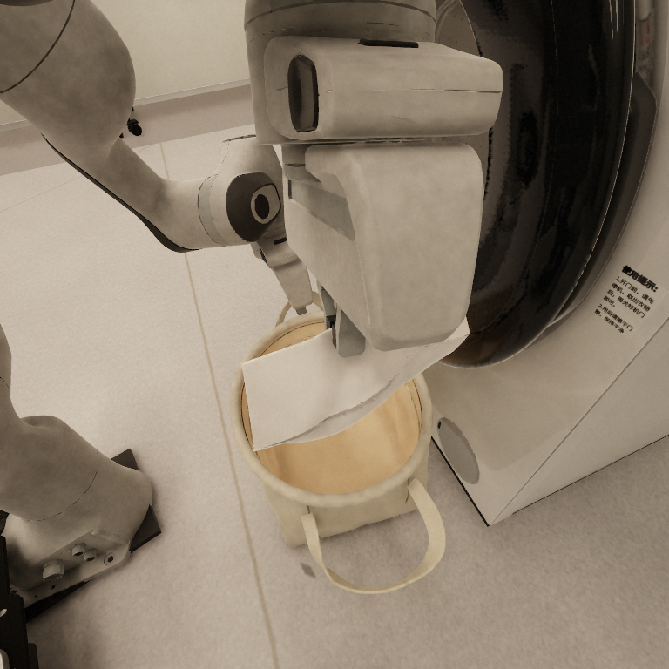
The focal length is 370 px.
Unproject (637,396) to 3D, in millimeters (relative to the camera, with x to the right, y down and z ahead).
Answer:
(281, 58, 347)

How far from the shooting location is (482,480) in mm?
528

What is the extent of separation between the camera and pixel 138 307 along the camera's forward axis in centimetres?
95.8

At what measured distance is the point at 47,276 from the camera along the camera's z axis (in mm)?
1069

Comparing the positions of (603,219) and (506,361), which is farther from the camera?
(506,361)

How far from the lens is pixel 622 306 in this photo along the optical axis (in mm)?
253

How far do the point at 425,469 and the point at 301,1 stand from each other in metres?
0.478

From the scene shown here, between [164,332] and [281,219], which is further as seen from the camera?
[164,332]

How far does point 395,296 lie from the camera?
131 mm

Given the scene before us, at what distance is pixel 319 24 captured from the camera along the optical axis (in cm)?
14.1

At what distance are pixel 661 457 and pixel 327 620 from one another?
59.9 centimetres

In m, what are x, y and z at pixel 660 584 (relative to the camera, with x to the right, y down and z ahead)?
(0.446, 0.343, 0.511)

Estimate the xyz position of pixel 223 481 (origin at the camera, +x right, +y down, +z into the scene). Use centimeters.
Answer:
(-19.1, 25.2, 64.3)

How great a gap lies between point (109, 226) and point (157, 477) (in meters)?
0.944

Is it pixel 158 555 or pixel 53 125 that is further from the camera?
pixel 158 555

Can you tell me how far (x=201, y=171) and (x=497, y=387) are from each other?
145.7 cm

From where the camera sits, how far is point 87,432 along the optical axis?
72.2cm

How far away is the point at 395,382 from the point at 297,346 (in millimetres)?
91

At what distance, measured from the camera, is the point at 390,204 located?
0.398 ft

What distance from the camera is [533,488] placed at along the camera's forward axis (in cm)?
46.7

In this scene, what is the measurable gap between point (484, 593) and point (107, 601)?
1.750 feet

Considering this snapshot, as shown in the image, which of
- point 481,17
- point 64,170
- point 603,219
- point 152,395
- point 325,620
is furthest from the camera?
point 64,170

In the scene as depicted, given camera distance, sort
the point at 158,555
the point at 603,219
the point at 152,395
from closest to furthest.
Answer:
the point at 603,219 → the point at 158,555 → the point at 152,395
